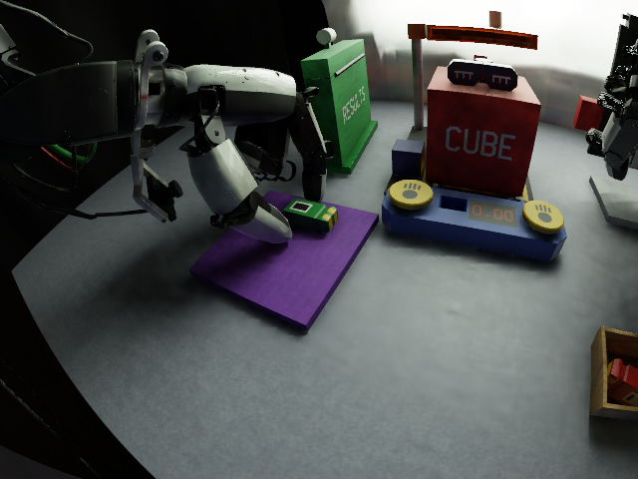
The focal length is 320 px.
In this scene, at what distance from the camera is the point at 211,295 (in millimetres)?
241

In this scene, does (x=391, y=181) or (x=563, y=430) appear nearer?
(x=563, y=430)

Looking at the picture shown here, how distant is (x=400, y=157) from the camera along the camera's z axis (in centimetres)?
30.2

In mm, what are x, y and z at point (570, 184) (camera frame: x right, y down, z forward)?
(288, -63, 276)

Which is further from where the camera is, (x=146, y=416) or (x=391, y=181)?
(x=391, y=181)

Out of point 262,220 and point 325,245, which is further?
point 325,245

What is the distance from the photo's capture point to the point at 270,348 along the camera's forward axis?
19.9 cm

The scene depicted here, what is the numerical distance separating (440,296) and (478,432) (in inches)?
3.86

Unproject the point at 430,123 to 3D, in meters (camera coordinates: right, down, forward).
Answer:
(0.101, -0.106, 0.262)

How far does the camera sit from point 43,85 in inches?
4.33

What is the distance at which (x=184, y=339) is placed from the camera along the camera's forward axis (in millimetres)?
212

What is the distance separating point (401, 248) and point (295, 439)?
0.163 m

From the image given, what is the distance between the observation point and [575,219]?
23.7 centimetres

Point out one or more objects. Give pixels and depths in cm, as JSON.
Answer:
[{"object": "cube cover", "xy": [459, 118], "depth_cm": 24.6}, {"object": "green block", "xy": [320, 219], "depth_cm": 25.6}, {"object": "blue block", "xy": [404, 153], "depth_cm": 29.7}, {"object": "purple square slab", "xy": [283, 284], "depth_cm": 22.8}, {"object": "timer", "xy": [404, 212], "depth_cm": 25.0}]

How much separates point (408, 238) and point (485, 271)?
0.233ft

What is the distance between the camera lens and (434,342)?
0.184m

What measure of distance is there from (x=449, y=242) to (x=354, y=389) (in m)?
0.142

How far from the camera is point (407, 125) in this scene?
0.423 metres
